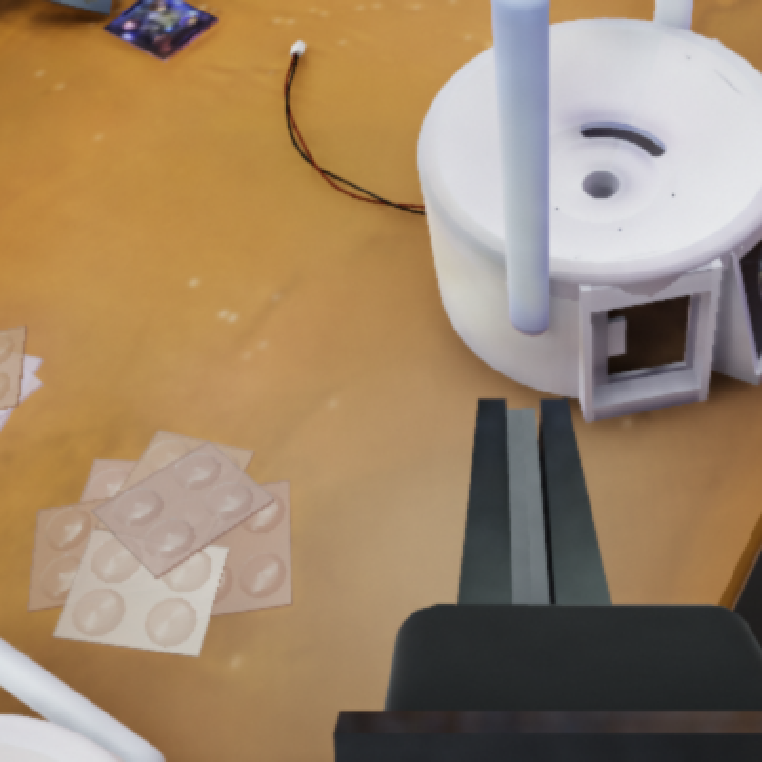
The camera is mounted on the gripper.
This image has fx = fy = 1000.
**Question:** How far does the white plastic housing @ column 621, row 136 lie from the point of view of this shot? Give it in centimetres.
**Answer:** The camera is 31.7 centimetres from the white plastic housing @ column 621, row 136.

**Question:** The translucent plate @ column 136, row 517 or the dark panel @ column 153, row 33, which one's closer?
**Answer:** Closer: the translucent plate

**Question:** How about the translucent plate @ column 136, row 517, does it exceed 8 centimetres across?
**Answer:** no

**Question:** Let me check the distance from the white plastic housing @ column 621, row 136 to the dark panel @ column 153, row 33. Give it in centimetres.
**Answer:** Best guess: 18.7 centimetres.

